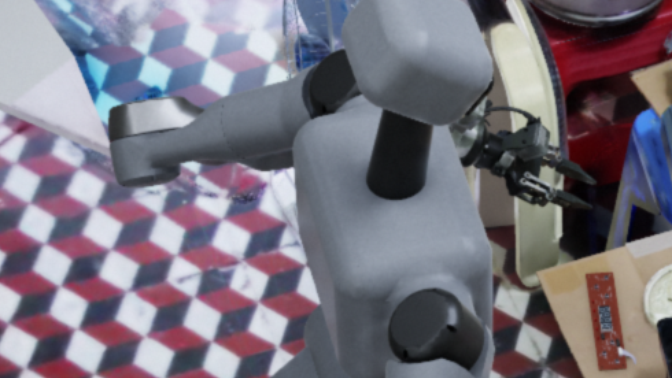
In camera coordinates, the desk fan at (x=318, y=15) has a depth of 5.2 m.
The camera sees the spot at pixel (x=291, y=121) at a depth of 4.1 m.
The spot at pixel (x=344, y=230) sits 3.9 m from the camera.
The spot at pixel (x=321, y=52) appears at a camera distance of 5.2 m.
